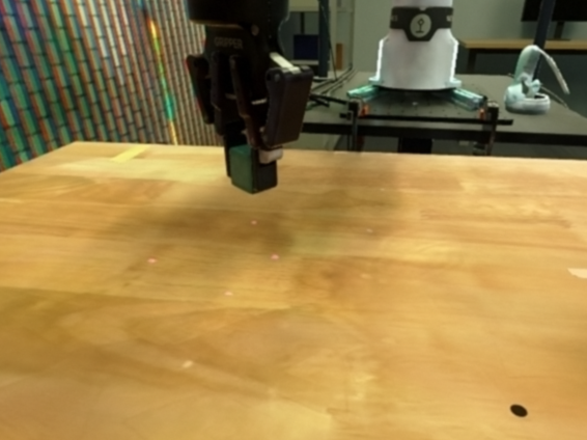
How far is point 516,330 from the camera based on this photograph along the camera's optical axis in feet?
0.834

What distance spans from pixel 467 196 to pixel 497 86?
899 mm

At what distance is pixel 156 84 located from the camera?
1284 millimetres

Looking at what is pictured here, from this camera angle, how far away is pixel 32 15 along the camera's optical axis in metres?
0.883

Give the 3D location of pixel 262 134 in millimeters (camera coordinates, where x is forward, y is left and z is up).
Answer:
(340, 22, 63)

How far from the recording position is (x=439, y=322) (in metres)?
0.264

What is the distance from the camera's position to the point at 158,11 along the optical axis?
4.252 ft

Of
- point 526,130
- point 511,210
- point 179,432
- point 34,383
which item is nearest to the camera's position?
point 179,432

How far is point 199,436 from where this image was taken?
7.59 inches

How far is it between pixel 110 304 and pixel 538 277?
0.298m

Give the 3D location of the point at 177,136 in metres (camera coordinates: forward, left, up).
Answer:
(1.400, 0.352, 0.249)

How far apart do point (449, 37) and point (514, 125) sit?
219mm

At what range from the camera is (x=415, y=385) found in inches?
8.52

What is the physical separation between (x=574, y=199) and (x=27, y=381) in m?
0.489

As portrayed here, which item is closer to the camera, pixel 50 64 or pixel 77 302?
pixel 77 302

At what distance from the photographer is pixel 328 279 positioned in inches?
12.29

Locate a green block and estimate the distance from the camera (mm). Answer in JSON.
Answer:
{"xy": [242, 166], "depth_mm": 382}

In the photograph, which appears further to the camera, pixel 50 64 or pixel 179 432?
pixel 50 64
